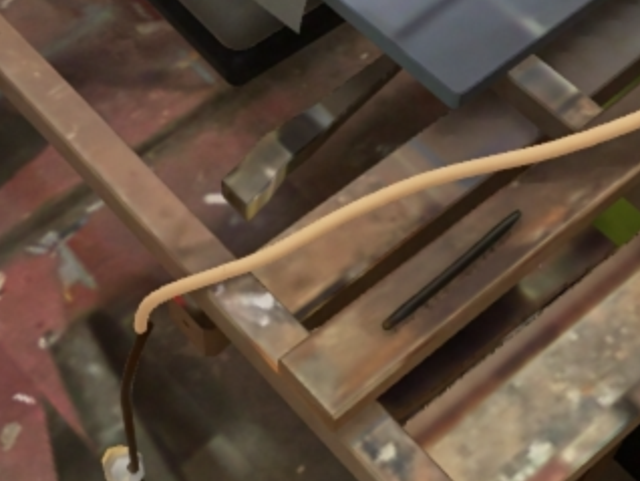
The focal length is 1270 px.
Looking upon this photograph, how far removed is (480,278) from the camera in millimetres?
885

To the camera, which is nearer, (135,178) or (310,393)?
(310,393)

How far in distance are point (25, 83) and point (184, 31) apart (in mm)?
1091

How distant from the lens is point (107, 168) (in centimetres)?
95.4

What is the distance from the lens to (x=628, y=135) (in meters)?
0.952

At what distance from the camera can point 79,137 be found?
0.967 metres

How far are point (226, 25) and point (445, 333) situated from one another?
1.168m

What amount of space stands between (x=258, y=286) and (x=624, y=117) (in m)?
0.287

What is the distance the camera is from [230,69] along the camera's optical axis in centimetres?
200.5

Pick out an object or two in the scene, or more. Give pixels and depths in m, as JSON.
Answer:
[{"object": "black pen", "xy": [441, 284], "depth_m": 0.872}, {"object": "long brown beam", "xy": [592, 180], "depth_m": 0.931}]

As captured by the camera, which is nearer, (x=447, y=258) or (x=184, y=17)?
(x=447, y=258)

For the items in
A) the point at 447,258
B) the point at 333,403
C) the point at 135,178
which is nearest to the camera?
the point at 333,403

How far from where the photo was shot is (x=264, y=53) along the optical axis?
2.019 meters

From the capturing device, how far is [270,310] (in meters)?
0.898

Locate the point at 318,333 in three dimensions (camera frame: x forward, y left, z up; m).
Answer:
(0.858, 0.001, -0.062)

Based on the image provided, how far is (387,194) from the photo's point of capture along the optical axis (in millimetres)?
908

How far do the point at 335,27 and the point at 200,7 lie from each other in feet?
0.808

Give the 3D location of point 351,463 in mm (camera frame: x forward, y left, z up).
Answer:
(865, -20, -149)
